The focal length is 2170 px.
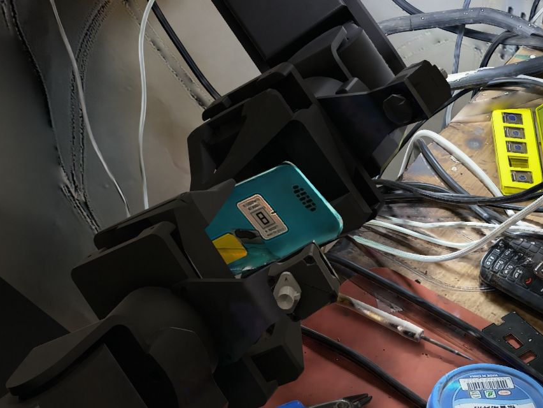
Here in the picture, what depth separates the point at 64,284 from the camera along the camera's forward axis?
7.308 feet

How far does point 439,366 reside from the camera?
1.280 m

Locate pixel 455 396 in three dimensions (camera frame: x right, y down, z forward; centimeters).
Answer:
(10.5, 11.0, 124.4)

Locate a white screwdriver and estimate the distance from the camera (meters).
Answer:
(399, 327), 1.291 meters

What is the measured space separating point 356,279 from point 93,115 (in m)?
0.750

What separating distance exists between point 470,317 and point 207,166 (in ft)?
0.686

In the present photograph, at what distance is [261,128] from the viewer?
118.6cm

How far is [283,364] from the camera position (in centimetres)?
107.8

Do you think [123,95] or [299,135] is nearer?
[299,135]

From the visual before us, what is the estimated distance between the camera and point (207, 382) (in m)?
1.030

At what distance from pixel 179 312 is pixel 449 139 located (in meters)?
0.436

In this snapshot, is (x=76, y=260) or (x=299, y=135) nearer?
(x=299, y=135)

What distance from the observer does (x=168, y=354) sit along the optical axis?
1.008 metres

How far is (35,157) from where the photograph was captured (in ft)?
6.979

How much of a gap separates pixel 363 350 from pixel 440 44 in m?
0.485

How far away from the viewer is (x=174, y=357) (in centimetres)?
100.9

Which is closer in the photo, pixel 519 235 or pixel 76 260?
pixel 519 235

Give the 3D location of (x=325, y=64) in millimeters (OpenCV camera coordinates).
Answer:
(32, -82, 1268)

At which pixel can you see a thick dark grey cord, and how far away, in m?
[480,14], 1.512 m
